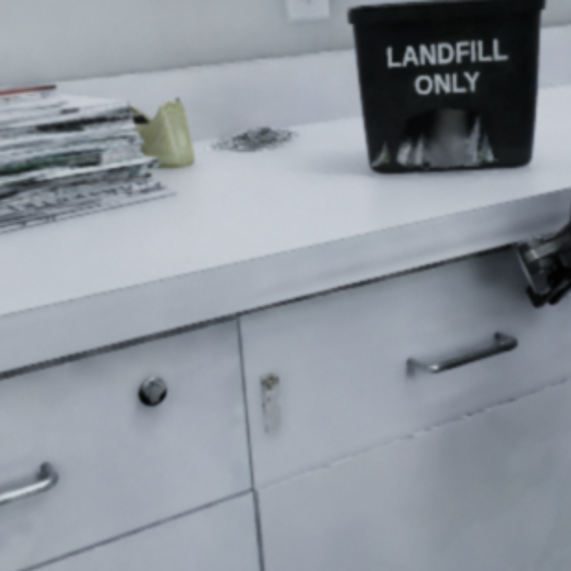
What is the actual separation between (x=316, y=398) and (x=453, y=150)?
30.7cm

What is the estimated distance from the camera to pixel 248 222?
80.6 cm

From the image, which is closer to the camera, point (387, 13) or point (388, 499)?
point (388, 499)

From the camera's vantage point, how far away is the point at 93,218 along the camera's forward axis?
865mm

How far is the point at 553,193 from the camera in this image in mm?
836

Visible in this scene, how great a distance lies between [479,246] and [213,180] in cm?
32.4

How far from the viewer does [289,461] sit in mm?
783

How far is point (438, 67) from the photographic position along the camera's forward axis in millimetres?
915

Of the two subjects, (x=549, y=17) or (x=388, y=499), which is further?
(x=549, y=17)

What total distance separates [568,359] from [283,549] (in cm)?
33.9

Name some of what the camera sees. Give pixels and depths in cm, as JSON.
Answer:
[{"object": "black waste basket", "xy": [400, 84], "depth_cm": 92.5}]

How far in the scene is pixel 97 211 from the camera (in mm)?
889

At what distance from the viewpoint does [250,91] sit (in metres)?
1.332

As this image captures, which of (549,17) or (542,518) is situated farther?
(549,17)

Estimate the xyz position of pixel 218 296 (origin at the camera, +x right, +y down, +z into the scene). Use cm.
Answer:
(-4.8, 0.8, 68.5)

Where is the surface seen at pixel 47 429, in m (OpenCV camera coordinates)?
(-0.165, 0.100, 0.667)

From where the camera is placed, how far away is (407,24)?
905 millimetres

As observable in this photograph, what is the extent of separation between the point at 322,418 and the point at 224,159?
439 mm
